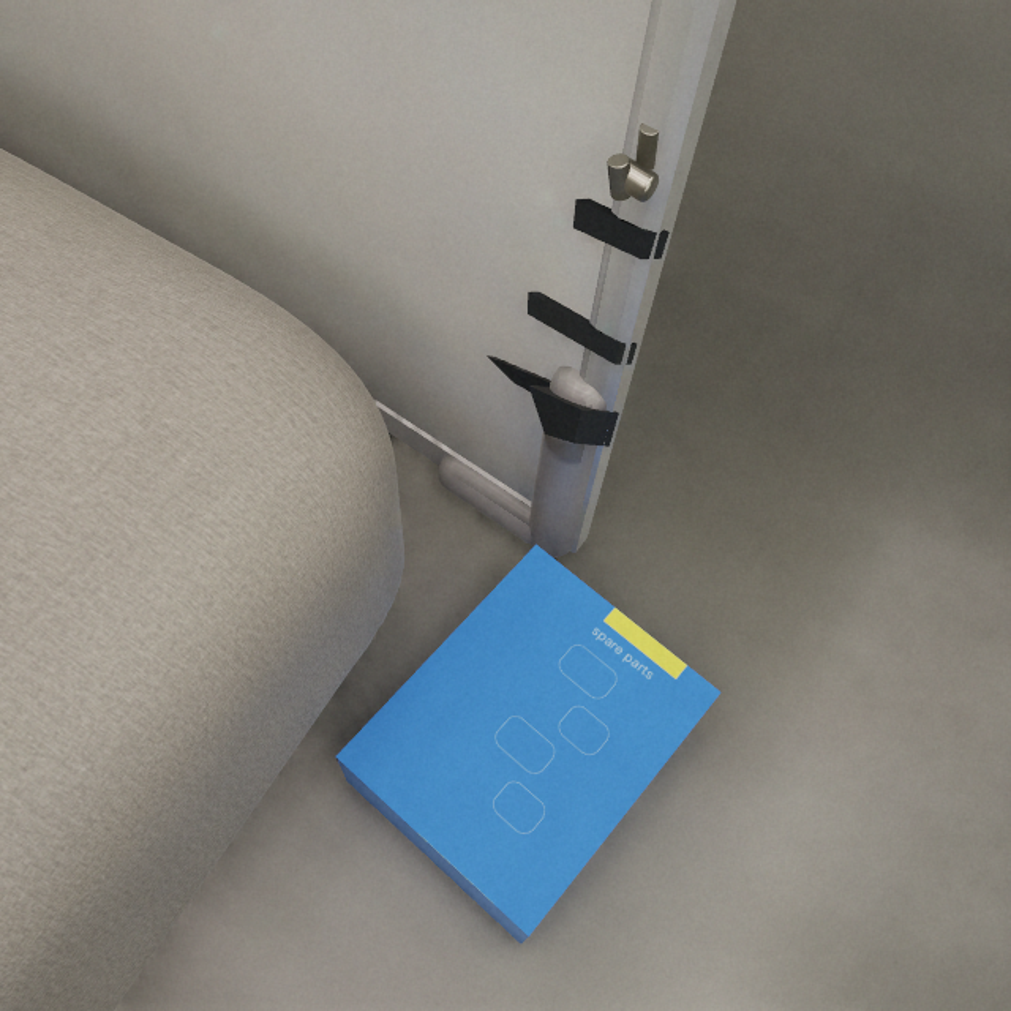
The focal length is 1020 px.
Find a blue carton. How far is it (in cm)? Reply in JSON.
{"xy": [564, 675], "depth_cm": 71.9}
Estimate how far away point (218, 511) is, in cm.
48.0
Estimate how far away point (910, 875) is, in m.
0.752
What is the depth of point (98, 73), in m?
0.722
